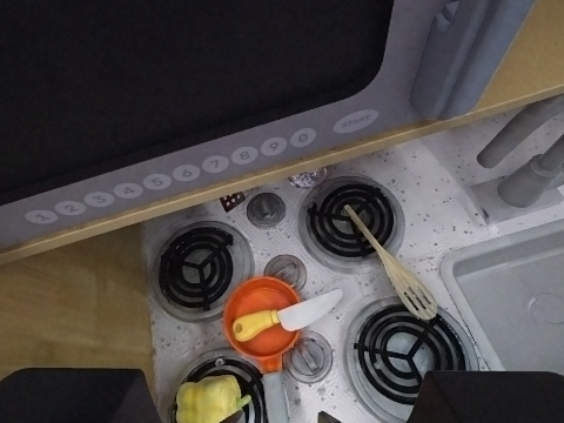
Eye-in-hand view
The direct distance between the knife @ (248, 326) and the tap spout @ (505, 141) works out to 29.9 cm.
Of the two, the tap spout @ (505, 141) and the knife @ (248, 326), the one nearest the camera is the tap spout.
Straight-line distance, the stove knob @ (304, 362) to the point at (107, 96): 31.9 cm.
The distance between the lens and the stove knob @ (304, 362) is 34.9 cm.
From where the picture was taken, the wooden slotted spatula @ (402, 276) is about 36.8 cm away.
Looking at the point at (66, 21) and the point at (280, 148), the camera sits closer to the point at (66, 21).
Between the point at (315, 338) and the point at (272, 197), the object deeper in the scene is the point at (272, 197).
